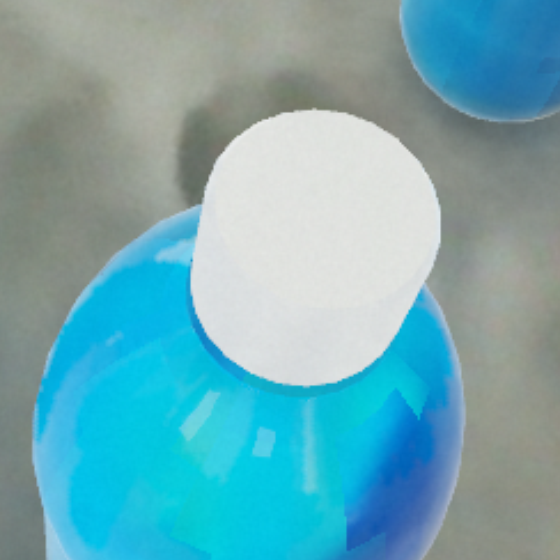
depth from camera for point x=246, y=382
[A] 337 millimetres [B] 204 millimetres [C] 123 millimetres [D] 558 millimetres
B
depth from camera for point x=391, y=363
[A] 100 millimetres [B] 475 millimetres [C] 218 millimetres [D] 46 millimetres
C
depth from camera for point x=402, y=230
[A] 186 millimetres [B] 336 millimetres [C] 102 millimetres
A
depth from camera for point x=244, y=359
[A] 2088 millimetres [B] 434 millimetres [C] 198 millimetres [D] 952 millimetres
C
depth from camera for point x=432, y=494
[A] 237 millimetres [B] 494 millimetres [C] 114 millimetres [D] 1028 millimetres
A
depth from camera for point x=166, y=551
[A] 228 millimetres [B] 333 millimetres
A
